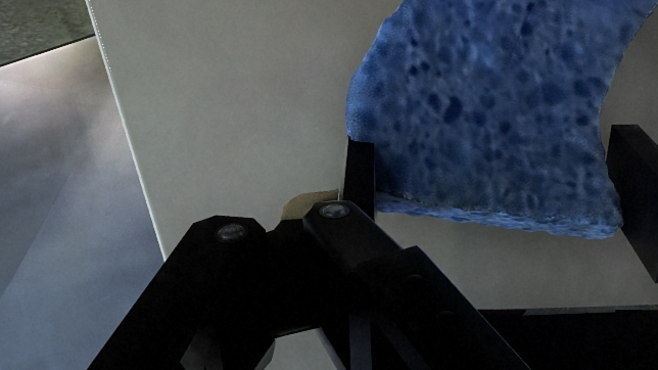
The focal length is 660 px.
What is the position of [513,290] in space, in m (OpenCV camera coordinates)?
(0.057, 0.033, 0.202)

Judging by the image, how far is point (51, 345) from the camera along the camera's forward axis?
1.238ft

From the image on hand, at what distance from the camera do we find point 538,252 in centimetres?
20.4

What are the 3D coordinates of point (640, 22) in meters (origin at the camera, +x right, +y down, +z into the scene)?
(0.077, -0.040, 0.157)

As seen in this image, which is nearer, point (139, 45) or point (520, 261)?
point (520, 261)

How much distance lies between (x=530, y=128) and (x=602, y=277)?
0.238 feet

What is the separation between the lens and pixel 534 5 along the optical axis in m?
0.16

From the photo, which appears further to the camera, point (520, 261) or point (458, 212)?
point (520, 261)

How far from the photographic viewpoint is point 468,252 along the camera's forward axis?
0.673ft

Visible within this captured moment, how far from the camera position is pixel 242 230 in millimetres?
117

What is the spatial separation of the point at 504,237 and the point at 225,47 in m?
0.11

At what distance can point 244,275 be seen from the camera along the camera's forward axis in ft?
0.36

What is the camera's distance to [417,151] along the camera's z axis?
15.4 centimetres

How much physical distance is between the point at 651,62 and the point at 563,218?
100 millimetres

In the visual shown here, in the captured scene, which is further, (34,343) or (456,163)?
(34,343)

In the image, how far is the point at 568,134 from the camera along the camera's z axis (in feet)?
0.50

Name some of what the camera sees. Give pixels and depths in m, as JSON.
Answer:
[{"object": "blue sponge", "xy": [538, 22], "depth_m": 0.160}]

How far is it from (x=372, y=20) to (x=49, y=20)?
0.24m
